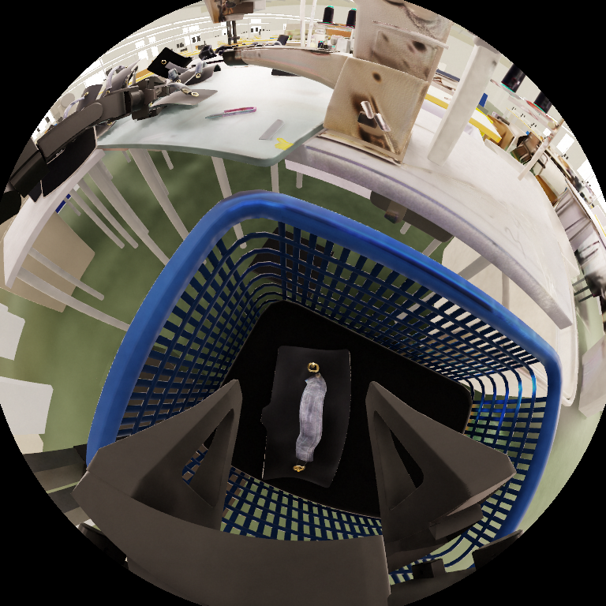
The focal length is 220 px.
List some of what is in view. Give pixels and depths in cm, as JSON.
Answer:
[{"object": "blue crate", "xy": [106, 423], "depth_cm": 14.0}]

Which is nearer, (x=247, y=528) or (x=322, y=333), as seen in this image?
(x=247, y=528)

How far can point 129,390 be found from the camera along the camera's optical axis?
17.3 centimetres

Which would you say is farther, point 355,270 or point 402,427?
point 355,270

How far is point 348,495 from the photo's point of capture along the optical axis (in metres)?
0.28

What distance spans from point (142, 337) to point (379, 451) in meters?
0.22

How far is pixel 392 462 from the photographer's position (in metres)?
0.07

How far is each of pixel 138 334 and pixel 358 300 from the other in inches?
11.75

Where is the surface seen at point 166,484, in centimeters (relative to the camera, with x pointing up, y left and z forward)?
(-4.7, 3.5, 3.5)

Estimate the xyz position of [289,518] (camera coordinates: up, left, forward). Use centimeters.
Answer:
(-35.9, 2.2, 24.0)

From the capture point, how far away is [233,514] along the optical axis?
20.4 cm

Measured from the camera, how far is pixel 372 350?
14.77 inches

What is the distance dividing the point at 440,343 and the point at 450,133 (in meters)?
0.37

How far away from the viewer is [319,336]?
0.38m

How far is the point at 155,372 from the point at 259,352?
0.18 meters

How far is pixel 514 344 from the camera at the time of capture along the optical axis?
0.22 metres

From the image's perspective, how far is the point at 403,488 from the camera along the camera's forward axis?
6.3 cm

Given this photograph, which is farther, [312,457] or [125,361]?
[312,457]
